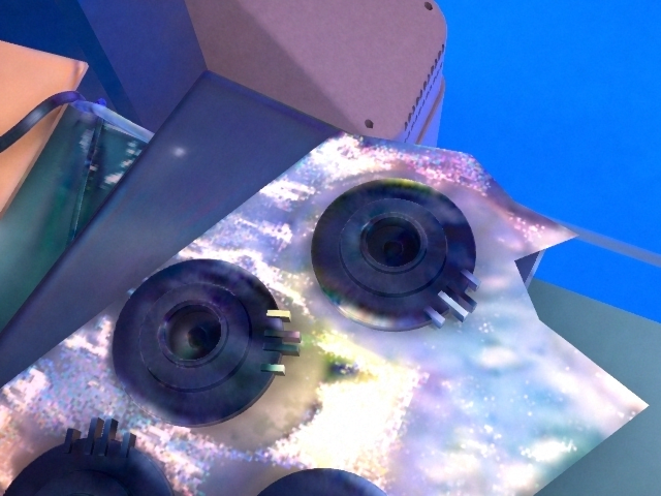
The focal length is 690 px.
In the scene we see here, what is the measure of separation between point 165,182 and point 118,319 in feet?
0.18

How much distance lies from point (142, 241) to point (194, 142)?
1.72 inches

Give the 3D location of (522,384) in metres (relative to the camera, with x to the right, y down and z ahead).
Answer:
(0.059, 0.042, 0.214)

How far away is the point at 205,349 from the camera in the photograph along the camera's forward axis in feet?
0.72

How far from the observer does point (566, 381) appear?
214mm

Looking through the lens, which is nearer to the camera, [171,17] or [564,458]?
[564,458]

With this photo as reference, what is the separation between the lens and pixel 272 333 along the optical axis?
0.22m

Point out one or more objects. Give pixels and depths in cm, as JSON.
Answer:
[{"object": "dark cable", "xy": [13, 135], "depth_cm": 31.5}, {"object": "dark disc", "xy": [231, 335], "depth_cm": 21.6}]

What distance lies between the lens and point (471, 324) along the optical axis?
223 millimetres

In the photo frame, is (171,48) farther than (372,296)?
Yes

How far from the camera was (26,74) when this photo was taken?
35.0 centimetres

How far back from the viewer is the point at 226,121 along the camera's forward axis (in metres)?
0.26

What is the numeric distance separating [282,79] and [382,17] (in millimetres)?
141

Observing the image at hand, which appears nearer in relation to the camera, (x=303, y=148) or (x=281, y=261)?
(x=281, y=261)

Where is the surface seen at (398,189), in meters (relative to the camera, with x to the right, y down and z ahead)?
(0.023, -0.020, 0.238)

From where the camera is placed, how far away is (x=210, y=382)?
0.21 meters

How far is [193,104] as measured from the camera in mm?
268

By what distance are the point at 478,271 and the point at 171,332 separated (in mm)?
102
